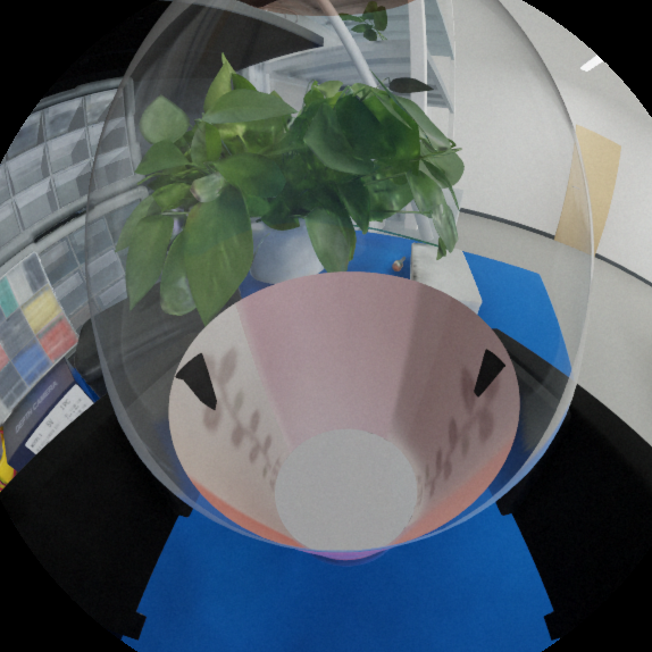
As seen in the photo, which lies farther from the camera: point column 398, row 323 or the clear bottle at column 357, row 163?

point column 398, row 323

In this photo, does point column 290, row 360 lie less than 4 inches from the point the shot was taken from?

yes

the depth at point column 341, row 370?

3.7 inches

Check: point column 351, row 304 nearer than 1.5 inches to camera?

no

From this vantage point, how far off is point column 245, row 315?

2.6 inches

